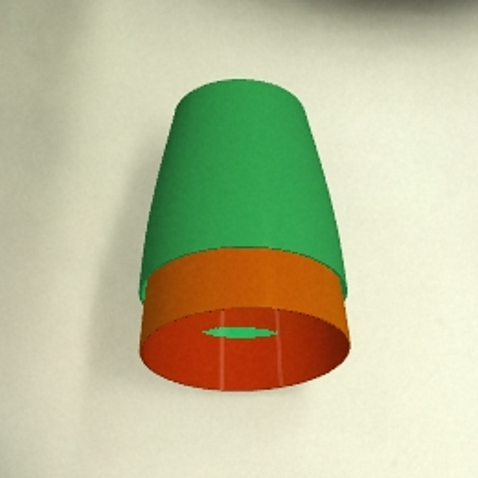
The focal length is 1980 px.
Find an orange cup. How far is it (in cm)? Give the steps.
Location: (250, 282)
Edges: (142, 319), (347, 319)
Apparent size = 347 − 142 = 205 px
Real size ≈ 7.4 cm
Depth = focal length × real size ÷ apparent size = 1980 × 7.4 ÷ 205 = 71.5 cm
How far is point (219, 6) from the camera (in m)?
0.817
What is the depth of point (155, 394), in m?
0.762
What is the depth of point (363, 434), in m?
0.769
